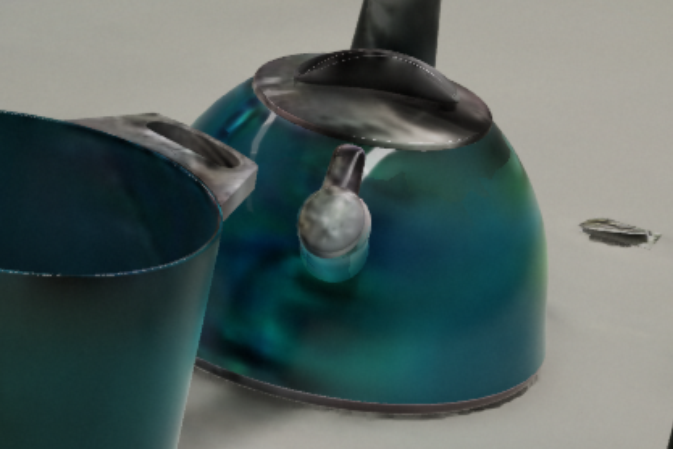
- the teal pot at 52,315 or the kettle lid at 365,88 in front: the teal pot
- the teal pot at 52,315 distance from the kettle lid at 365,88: 0.2 metres
